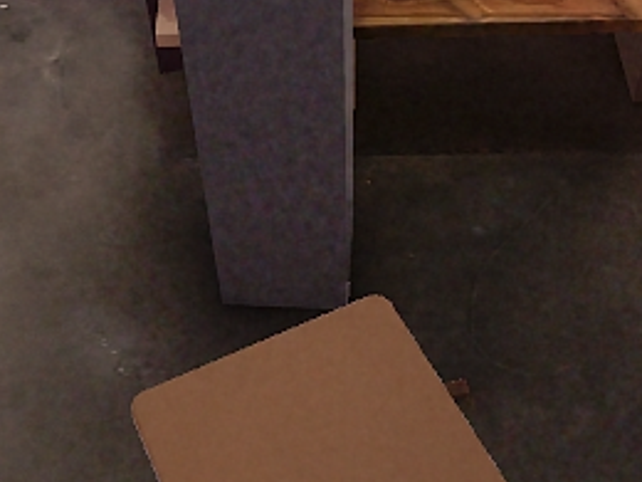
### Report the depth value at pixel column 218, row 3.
~902 mm

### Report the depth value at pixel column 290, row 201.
~1103 mm

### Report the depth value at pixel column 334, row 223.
~1126 mm

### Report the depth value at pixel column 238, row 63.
~955 mm

